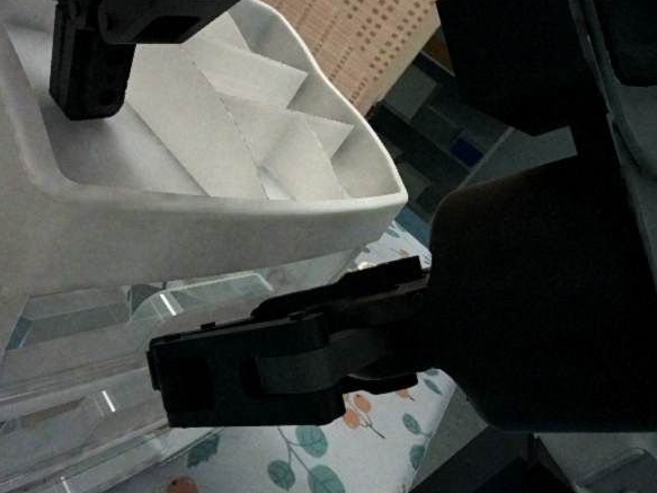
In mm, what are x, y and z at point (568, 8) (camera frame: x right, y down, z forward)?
(48, -48, 107)

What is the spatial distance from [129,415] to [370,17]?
3.466 ft

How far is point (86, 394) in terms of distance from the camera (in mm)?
182

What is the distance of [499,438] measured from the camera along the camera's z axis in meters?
0.677

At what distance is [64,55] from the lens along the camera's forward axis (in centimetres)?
16.4

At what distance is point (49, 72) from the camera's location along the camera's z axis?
19.9cm

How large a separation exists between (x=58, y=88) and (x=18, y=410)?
111 mm

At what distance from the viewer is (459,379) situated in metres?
0.136

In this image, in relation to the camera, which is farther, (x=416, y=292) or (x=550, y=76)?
(x=416, y=292)

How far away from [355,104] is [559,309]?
1.096 metres

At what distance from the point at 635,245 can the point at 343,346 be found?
0.070 metres

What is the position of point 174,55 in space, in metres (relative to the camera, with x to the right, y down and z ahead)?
(-0.064, -0.079, 0.205)

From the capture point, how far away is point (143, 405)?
25.8 cm

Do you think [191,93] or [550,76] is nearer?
[550,76]

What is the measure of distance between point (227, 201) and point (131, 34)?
0.055 metres

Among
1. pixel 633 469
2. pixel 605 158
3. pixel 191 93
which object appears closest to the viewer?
pixel 605 158

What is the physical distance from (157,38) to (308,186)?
0.111m

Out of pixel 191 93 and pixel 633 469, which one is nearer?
pixel 191 93

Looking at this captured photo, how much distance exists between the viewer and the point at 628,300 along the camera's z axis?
11.3cm

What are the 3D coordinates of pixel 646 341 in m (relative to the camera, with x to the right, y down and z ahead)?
(0.066, 0.020, 0.113)

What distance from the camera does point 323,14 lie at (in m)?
1.138

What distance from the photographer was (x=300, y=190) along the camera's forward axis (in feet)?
0.813

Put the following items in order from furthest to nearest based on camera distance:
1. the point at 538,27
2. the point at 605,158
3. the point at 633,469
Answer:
the point at 633,469, the point at 605,158, the point at 538,27
